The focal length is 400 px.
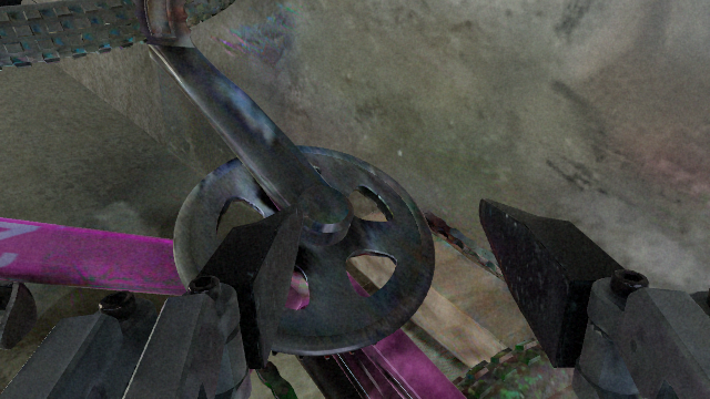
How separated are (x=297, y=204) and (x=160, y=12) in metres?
0.183

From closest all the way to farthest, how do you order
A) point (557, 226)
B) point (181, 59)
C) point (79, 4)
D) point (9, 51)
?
point (557, 226) → point (181, 59) → point (9, 51) → point (79, 4)

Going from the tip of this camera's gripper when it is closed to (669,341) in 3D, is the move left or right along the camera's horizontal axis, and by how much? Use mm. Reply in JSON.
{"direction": "right", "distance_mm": 25}

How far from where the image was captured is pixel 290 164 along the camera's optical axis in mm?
236

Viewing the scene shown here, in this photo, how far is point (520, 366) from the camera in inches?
9.44

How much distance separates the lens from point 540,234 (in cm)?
9.0

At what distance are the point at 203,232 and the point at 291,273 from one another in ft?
0.426

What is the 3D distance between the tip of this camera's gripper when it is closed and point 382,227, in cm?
11.7

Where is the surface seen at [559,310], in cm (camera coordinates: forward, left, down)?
(7.7, -3.9, 2.1)

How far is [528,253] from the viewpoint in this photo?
91 millimetres

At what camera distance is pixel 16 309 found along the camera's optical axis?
0.703 ft

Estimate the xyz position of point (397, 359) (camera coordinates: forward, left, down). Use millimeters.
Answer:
(210, -23, 85)

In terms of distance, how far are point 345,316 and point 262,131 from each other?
0.120m

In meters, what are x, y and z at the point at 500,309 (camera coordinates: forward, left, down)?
(0.468, -0.171, 0.130)

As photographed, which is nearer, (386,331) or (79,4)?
(386,331)

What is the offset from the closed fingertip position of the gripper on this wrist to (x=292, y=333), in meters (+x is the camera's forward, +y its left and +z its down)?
(0.058, 0.042, 0.062)

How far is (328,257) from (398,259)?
4.2 cm

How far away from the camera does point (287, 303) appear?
0.806ft

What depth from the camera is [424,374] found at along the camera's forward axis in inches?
8.10

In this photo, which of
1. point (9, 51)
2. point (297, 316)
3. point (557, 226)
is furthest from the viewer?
point (9, 51)

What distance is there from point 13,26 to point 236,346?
415mm

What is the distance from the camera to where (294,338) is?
190 mm

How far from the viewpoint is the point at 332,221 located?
0.214m

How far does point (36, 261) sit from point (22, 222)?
0.029 metres

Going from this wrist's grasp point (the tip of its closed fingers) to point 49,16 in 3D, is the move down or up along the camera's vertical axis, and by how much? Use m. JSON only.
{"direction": "up", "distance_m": 0.164}

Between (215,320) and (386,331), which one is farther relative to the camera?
(386,331)

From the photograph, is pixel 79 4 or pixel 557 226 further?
pixel 79 4
